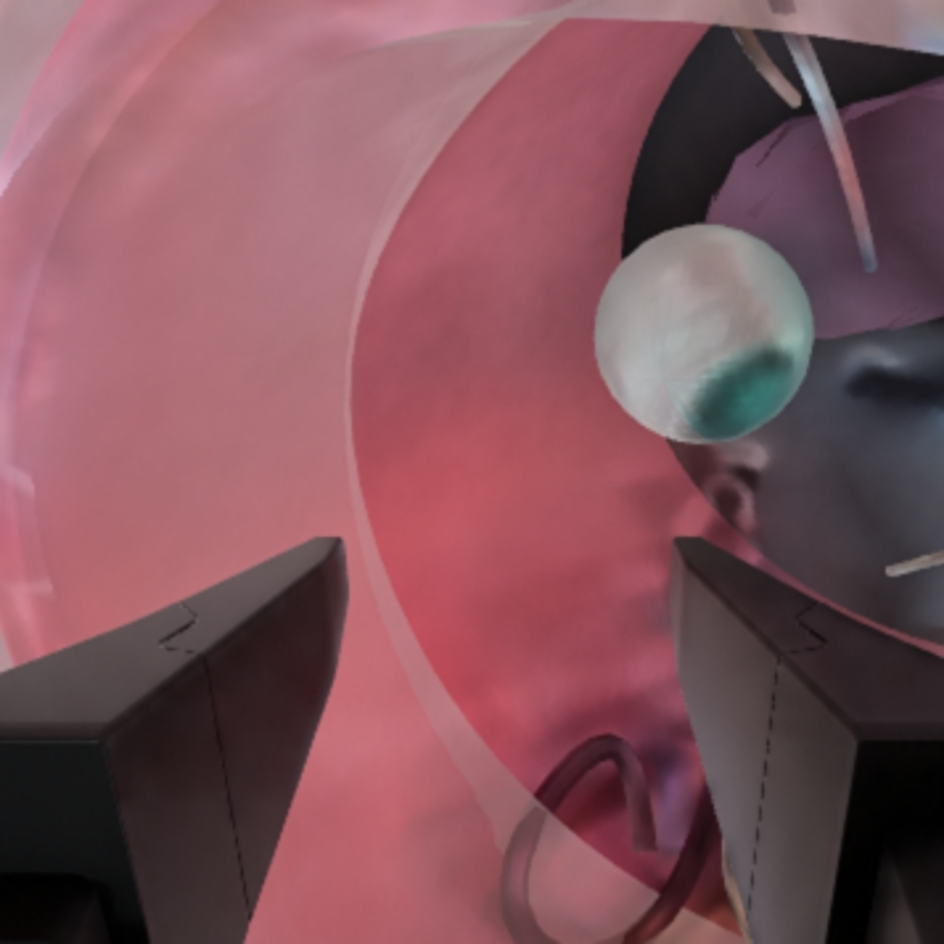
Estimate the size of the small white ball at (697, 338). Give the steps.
True span ≈ 4.0 cm
Endpoints: (626, 410), (781, 256)
Span in pixels = √((781 - 626)² + (410 - 256)²) = 218 px
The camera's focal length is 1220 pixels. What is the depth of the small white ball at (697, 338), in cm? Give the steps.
Distance from the camera = focal length · true span / span in pixels = 1220 · 4.0 / 218 = 22.4 cm
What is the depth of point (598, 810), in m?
0.23
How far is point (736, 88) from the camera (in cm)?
23.8
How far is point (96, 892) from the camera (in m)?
0.11
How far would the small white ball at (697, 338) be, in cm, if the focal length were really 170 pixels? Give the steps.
Distance from the camera = focal length · true span / span in pixels = 170 · 4.0 / 218 = 3.1 cm
